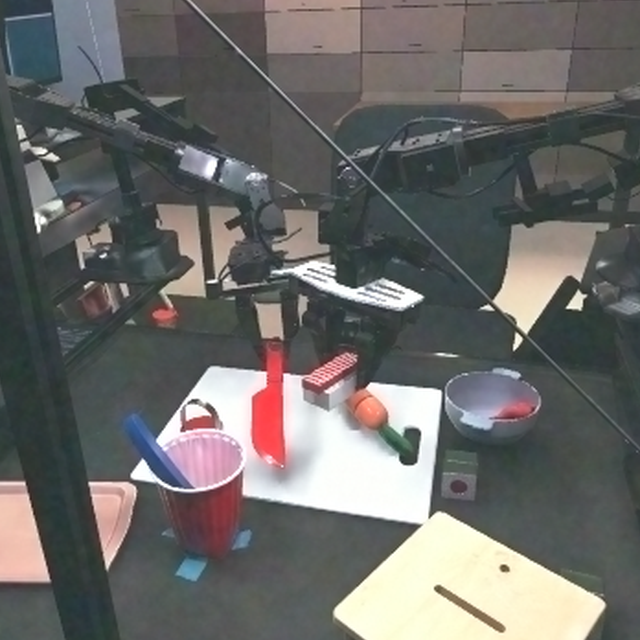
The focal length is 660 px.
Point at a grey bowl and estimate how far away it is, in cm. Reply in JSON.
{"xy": [468, 407], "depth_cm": 91.2}
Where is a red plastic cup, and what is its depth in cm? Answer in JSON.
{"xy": [199, 517], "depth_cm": 65.0}
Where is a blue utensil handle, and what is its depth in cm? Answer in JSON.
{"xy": [144, 445], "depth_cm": 64.6}
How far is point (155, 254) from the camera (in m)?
1.323
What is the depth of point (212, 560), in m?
0.690
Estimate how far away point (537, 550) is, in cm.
68.6
